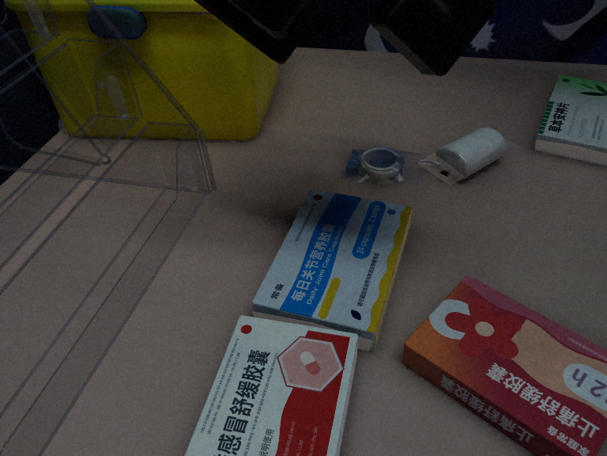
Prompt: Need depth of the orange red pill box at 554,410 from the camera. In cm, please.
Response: The orange red pill box at 554,410 lies at roughly 27.8 cm from the camera.

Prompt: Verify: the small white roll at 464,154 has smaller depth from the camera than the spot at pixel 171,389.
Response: no

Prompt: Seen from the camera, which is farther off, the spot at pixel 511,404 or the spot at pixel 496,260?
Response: Of the spot at pixel 511,404 and the spot at pixel 496,260, the one with the larger depth is the spot at pixel 496,260.

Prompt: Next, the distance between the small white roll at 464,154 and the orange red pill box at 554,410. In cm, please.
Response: The Euclidean distance from the small white roll at 464,154 to the orange red pill box at 554,410 measures 22.8 cm.

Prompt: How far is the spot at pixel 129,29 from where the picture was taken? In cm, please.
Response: The z-distance from the camera to the spot at pixel 129,29 is 43.9 cm.

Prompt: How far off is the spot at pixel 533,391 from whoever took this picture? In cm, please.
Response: The spot at pixel 533,391 has a depth from the camera of 28.7 cm.

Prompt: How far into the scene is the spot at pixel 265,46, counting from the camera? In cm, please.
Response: In camera coordinates, the spot at pixel 265,46 has a depth of 29.3 cm.

